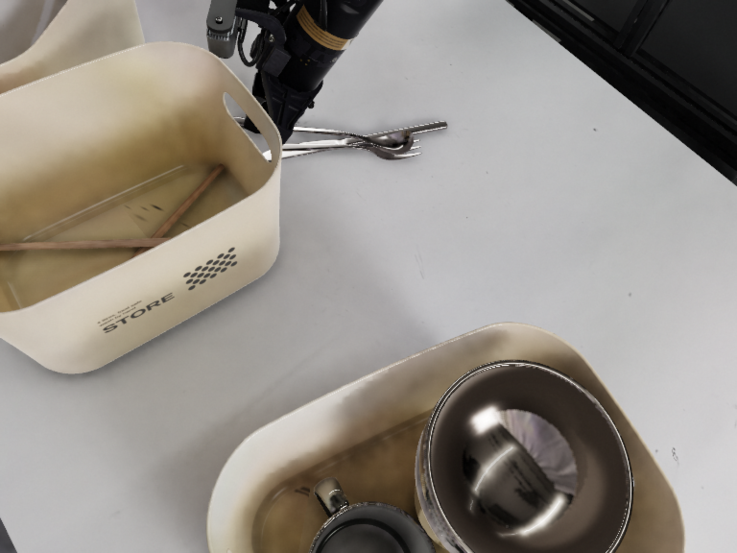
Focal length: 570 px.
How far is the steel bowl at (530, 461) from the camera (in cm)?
33.3
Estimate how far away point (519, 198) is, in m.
0.599
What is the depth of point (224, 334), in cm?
49.9
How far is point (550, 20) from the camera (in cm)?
81.8
